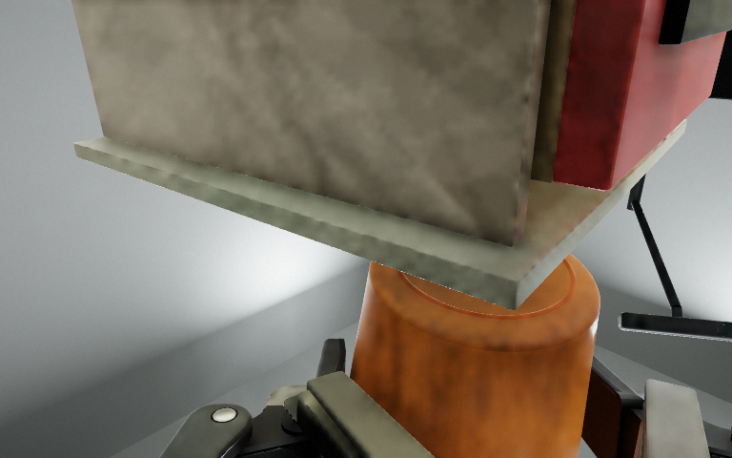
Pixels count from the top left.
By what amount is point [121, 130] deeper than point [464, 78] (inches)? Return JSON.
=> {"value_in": 3.2}
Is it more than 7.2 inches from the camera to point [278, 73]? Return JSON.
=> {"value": false}
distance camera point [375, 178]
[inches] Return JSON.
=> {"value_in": 3.6}
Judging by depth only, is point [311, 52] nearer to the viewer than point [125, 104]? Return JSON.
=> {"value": true}
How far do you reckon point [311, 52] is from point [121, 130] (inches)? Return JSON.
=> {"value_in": 3.6}
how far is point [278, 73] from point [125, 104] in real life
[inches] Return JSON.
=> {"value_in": 2.9}
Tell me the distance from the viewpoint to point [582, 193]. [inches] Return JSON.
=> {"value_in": 4.0}
